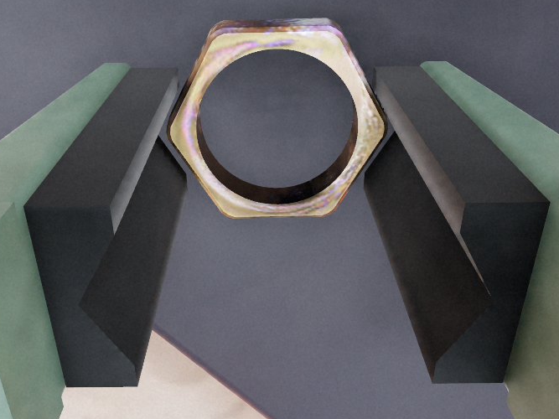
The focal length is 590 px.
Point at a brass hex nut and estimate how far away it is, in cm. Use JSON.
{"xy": [290, 202], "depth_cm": 10.1}
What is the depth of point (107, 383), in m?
0.062
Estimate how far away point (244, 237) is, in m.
0.146
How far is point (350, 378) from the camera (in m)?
0.169
